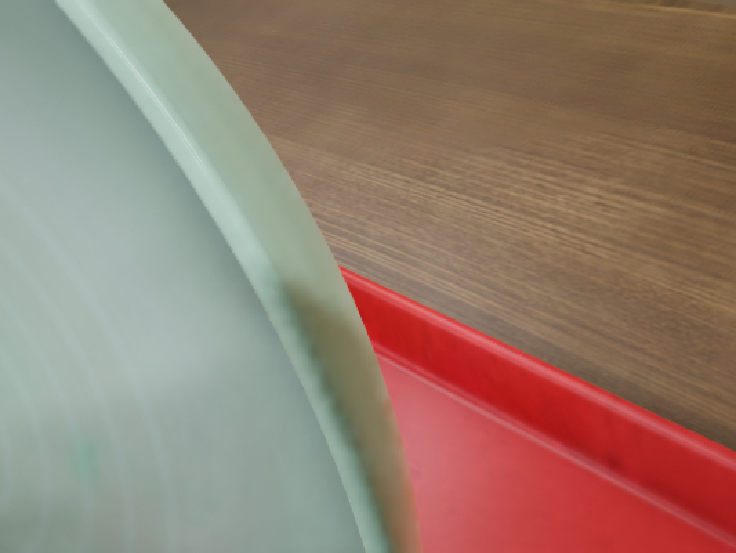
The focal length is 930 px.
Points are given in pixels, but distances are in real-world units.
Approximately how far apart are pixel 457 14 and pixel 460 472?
1.110 ft

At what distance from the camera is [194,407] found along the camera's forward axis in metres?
0.107

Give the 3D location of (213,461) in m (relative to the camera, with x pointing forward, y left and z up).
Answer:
(0.109, 0.018, -0.022)

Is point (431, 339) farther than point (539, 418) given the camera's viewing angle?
Yes

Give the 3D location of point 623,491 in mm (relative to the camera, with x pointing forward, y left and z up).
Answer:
(256, -71, -59)

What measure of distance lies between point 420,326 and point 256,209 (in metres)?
0.248

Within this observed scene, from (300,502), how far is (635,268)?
246 millimetres

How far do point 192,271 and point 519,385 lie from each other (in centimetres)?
20.0

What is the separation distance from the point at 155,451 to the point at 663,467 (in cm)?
17.4

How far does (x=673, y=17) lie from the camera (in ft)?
1.508

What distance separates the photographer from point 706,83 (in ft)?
1.328

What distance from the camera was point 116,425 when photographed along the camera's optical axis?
0.115 meters

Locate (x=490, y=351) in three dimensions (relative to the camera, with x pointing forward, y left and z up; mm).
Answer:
(292, -39, -24)

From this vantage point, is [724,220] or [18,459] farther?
[724,220]

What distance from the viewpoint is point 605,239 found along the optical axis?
0.345 metres

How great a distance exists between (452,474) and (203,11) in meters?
0.501

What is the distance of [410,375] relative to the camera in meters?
0.318

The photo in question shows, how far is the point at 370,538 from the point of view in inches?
2.90

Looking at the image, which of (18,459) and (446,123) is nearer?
(18,459)

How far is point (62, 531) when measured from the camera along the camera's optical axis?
0.130m

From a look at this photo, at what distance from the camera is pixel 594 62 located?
0.449 m

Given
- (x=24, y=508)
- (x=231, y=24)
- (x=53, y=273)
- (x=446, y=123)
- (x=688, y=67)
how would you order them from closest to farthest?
1. (x=53, y=273)
2. (x=24, y=508)
3. (x=688, y=67)
4. (x=446, y=123)
5. (x=231, y=24)

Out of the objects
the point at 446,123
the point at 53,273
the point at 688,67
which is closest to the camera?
the point at 53,273
